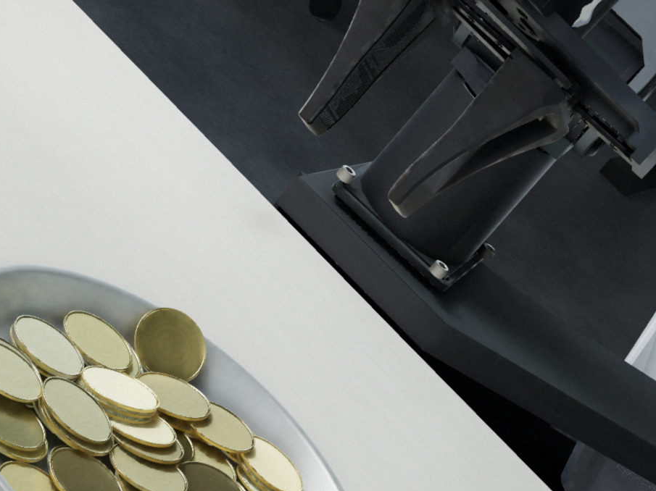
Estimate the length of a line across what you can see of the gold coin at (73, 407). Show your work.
Physical span ≈ 3.3 cm
Opposite edges: (45, 379), (107, 440)
Span in pixels = √((107 - 45)² + (440 - 379)²) = 87 px
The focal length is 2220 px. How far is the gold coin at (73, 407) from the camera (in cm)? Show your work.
Depth = focal length · physical span / span in pixels = 2220 · 3.3 / 87 = 84.2 cm
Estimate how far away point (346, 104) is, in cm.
85.7
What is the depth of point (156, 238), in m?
1.032
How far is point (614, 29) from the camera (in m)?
1.122
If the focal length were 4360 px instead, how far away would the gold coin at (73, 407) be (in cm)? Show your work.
Depth = focal length · physical span / span in pixels = 4360 · 3.3 / 87 = 165.4 cm
